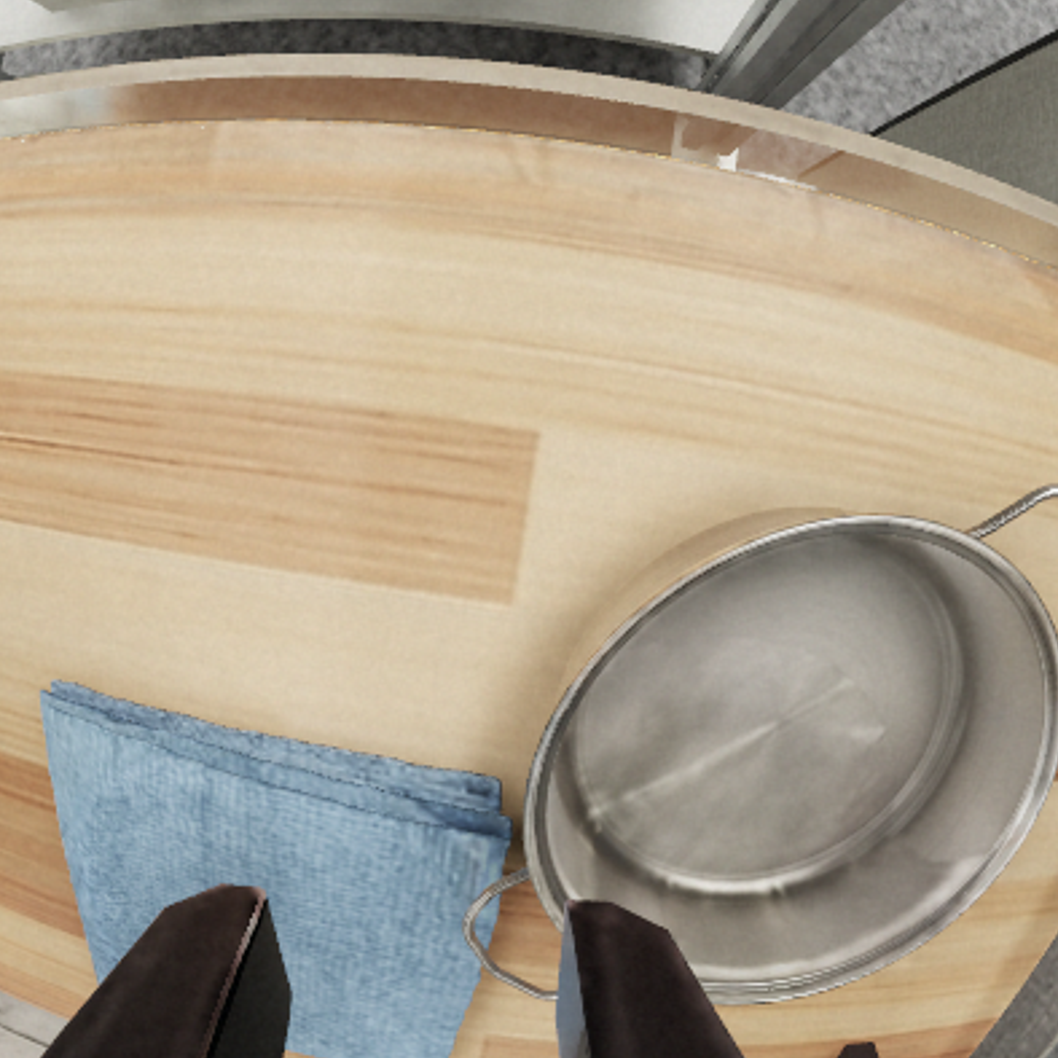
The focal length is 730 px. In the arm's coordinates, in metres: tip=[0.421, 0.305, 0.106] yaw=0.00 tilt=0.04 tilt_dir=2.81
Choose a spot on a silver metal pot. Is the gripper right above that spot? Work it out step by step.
Silver metal pot: at (882, 696)
Spot straight below the gripper: (462, 720)
Gap right in the picture ≈ 0.084 m
Gap up in the picture ≈ 0.003 m
Picture right, in the arm's axes = (cos(yaw), sin(yaw)) = (cos(0.00), sin(0.00)) = (1.000, 0.000)
Picture up, in the arm's axes = (-sin(yaw), cos(yaw)) = (0.000, 1.000)
Move = gap right * picture right + gap up * picture up = 0.084 * (1.000, 0.000) + 0.003 * (0.000, 1.000) = (0.084, 0.003) m
New position = tip + move = (0.421, 0.305) + (0.084, 0.003) = (0.505, 0.308) m
Distance to move = sqrt(0.084^2 + 0.003^2) = 0.084 m
Lined up (within 0.02 m)? 0.084 >= 0.02, so no
